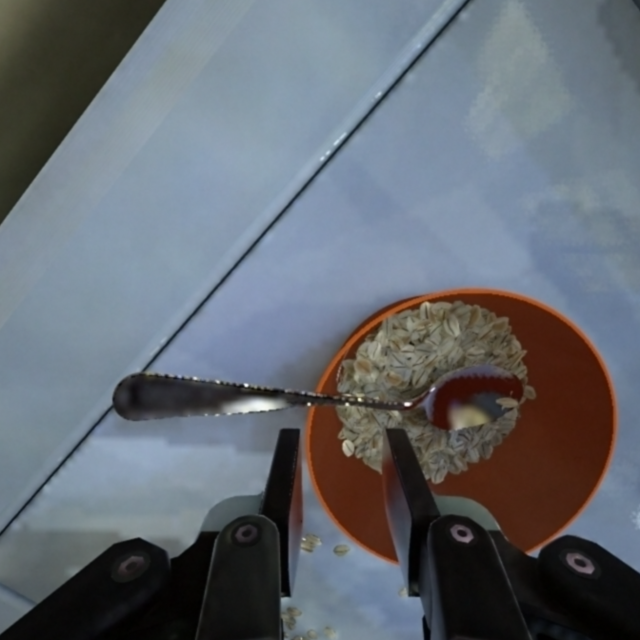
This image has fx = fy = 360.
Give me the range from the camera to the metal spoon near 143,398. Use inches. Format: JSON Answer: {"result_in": 4.2}
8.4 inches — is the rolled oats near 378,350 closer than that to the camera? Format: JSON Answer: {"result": true}
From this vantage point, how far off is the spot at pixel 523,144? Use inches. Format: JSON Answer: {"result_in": 6.2}
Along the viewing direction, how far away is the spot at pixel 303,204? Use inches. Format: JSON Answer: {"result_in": 6.5}
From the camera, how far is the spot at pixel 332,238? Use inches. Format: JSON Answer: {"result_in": 6.6}
